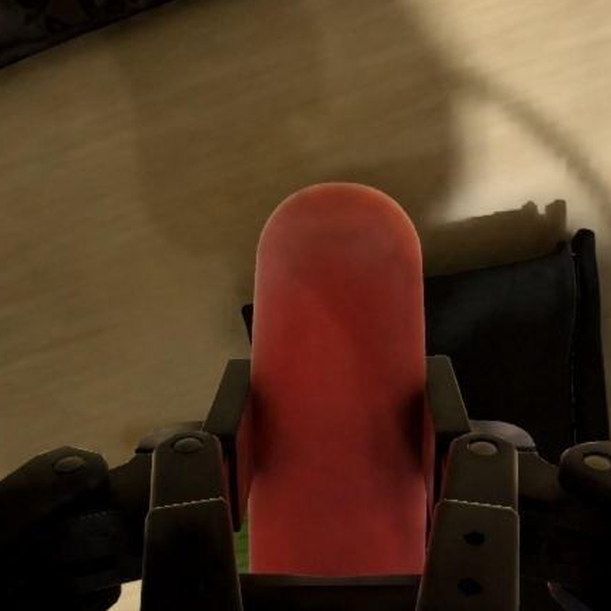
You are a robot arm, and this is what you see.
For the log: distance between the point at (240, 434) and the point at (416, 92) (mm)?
118
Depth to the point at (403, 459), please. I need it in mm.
152
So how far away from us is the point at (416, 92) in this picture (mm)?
201
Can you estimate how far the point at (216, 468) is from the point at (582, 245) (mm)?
127
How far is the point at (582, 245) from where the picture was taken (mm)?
192
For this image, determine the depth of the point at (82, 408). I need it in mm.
242
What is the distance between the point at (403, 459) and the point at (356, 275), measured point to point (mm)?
44
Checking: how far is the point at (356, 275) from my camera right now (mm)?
137
